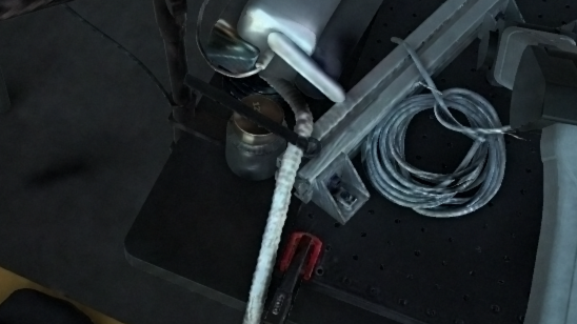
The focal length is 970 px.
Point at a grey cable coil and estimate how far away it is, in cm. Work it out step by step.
Position in the image: (492, 137)
Endpoints: (387, 113), (496, 192)
Span in pixels = √((496 - 387)² + (192 - 113)²) = 135 px
Real span ≈ 12.4 cm
Depth = focal length · real span / span in pixels = 970 · 12.4 / 135 = 89.1 cm
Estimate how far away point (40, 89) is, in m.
2.004
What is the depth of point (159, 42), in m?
2.083
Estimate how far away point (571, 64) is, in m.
0.653
